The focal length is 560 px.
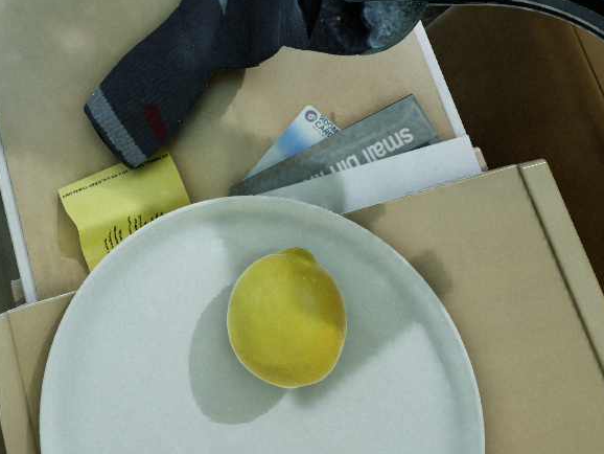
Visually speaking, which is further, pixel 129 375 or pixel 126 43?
pixel 126 43

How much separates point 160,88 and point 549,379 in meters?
0.313

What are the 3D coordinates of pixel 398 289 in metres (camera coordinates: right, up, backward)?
(0.055, -0.036, -0.398)

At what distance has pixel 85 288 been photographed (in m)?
0.342

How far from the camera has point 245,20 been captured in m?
0.398

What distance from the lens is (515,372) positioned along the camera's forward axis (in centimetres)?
42.0

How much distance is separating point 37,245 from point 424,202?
274mm

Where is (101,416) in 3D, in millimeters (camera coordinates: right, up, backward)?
(-128, -118, -356)

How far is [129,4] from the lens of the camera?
1.327 feet

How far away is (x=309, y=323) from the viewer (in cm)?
32.1

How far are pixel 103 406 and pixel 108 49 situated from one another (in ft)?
0.829

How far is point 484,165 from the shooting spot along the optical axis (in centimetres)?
48.8

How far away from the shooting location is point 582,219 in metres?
0.547

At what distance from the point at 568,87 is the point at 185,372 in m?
0.369

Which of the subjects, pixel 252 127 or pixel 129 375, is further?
pixel 252 127

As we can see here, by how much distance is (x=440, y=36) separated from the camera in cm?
63.5
